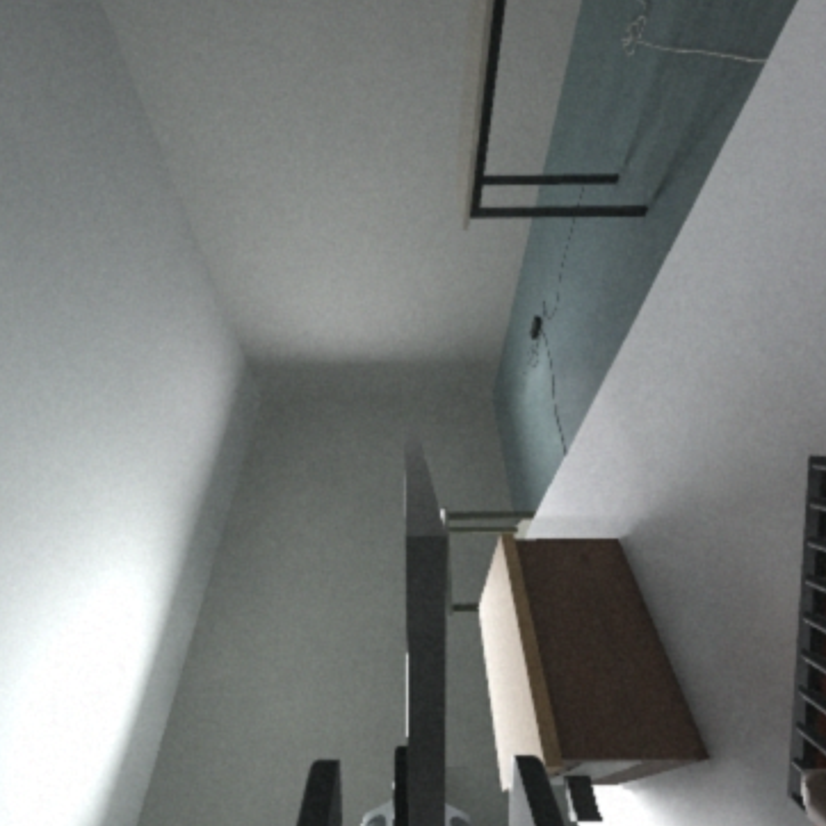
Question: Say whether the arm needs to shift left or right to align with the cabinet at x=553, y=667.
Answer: Right, as far as I can tell.

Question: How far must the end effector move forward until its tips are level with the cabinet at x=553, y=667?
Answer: I'd say 24.1 cm.

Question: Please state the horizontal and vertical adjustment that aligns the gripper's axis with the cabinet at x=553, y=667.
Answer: The gripper should go 12.5 cm to the right and 15.9 cm down.

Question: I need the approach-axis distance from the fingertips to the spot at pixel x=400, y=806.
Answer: Roughly 3.7 cm.

